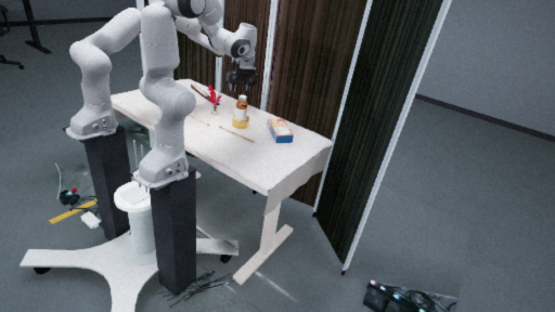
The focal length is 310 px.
1. Camera-to-point (x=273, y=15) range?
A: 111 cm
B: 175 cm
C: 436 cm
D: 277 cm
B
2. Tell me the distance from the camera to point (x=314, y=82).
A: 134 cm
B: 190 cm
B
3. How far apart, point to point, are point (x=314, y=82) and point (x=198, y=75)?
A: 89 cm
B: 357 cm
C: 44 cm
D: 178 cm
A
